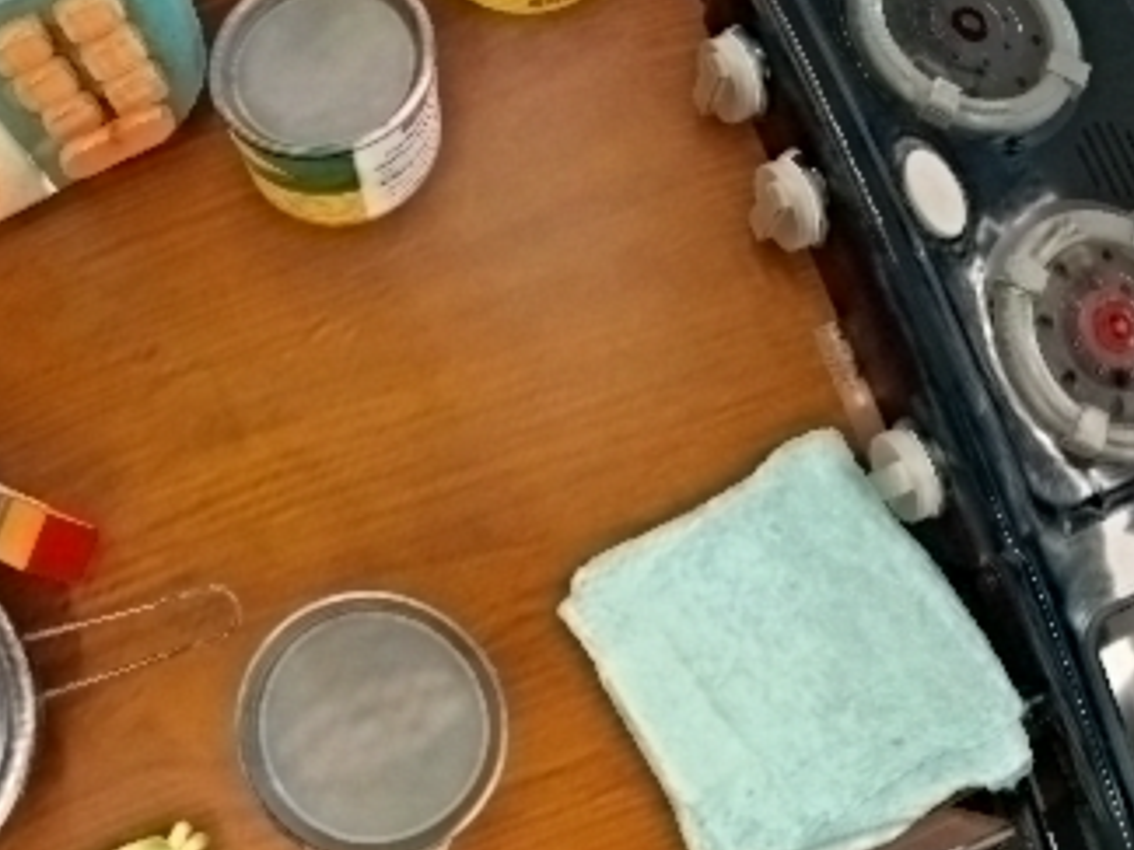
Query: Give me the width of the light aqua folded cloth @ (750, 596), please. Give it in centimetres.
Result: Something like 10.6 centimetres.
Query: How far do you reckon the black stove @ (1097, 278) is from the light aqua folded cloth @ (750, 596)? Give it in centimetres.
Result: Straight line: 15.1 centimetres.
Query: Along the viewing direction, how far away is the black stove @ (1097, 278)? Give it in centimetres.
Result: The depth is 34.3 centimetres.
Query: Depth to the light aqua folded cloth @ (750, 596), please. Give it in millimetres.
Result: It's roughly 356 millimetres from the lens.
